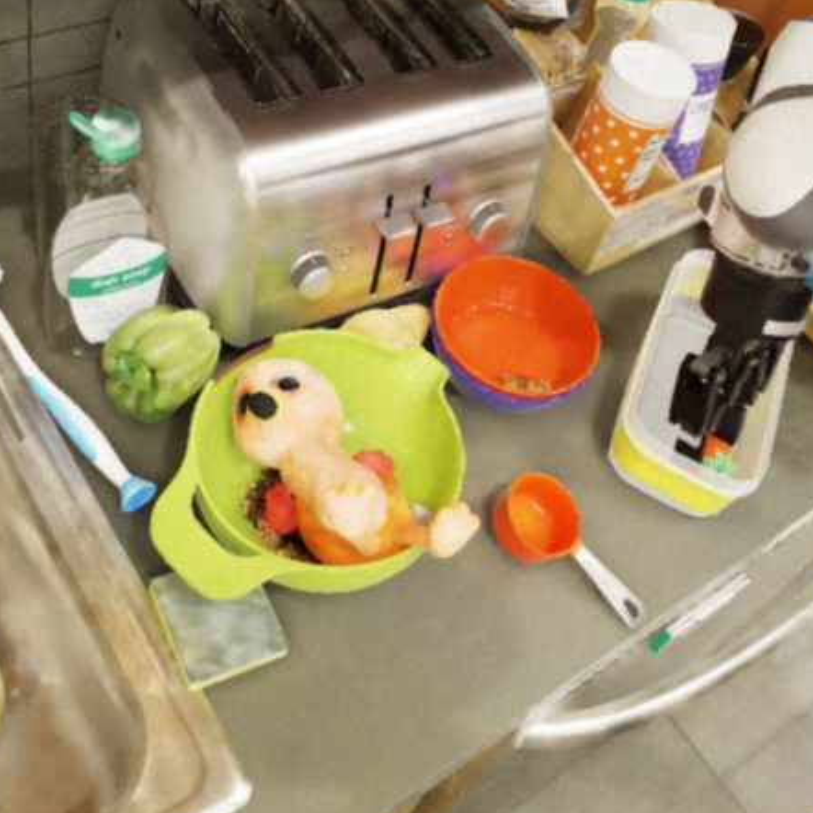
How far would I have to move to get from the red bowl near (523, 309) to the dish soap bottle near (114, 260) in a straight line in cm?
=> The distance from the red bowl near (523, 309) to the dish soap bottle near (114, 260) is 37.1cm.
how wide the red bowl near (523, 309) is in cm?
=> In reality, the red bowl near (523, 309) is 14.1cm wide.
